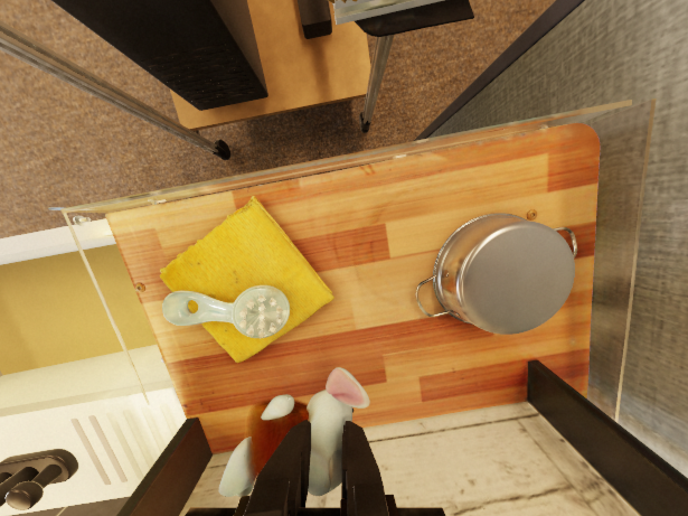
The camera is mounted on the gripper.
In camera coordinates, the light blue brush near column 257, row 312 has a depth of 160 mm.
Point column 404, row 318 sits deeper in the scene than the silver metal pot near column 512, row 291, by 38 mm.
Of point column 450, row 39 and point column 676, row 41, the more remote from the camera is point column 450, row 39.
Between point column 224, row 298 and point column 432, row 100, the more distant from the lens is point column 432, row 100.
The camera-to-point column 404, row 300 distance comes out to 184 mm.
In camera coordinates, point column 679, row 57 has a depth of 138 mm.
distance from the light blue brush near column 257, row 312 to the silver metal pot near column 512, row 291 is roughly 186 mm
